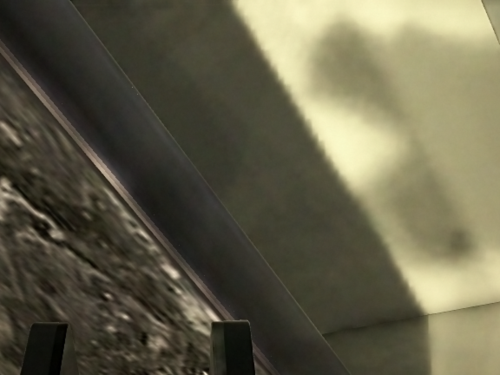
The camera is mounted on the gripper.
The picture puts the spot at pixel <436, 285> at a depth of 42.9 cm.
Looking down the gripper's axis, the fingertips are behind the spot at pixel <55, 169> by 9.1 cm.
With respect to the gripper tips, the lateral displacement of the spot at pixel <436, 285> is 18.0 cm to the right.
The left/right gap between the gripper fingers and the spot at pixel <138, 41> measures 1.7 cm to the left.
The lateral shift required before the jaws line up with the spot at pixel <55, 169> is 3.4 cm to the left.
Moving straight along its axis, the tool tip reaches the level of the spot at pixel <138, 41> after 26.2 cm.
